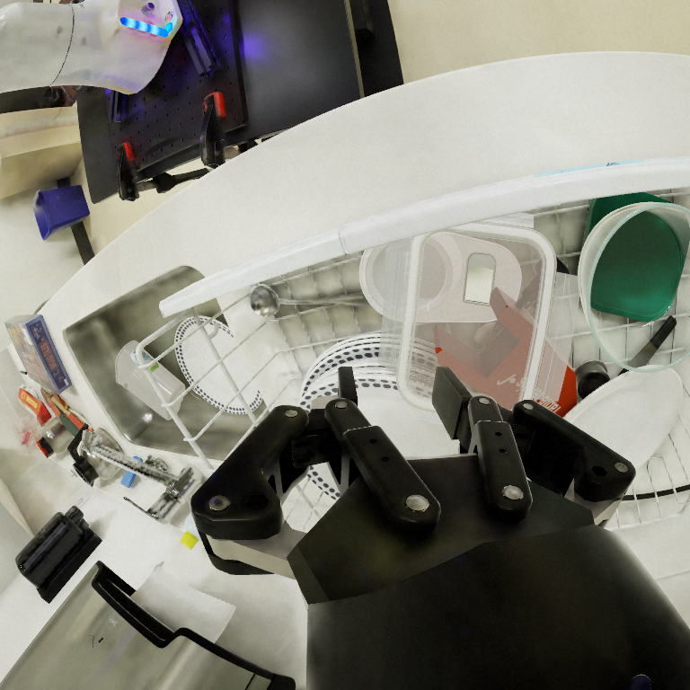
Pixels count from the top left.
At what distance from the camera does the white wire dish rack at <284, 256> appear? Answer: 240 mm
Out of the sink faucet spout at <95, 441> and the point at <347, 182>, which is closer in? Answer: the point at <347, 182>
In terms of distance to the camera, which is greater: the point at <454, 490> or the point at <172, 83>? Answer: the point at <172, 83>
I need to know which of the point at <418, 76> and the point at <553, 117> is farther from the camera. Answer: the point at <418, 76>
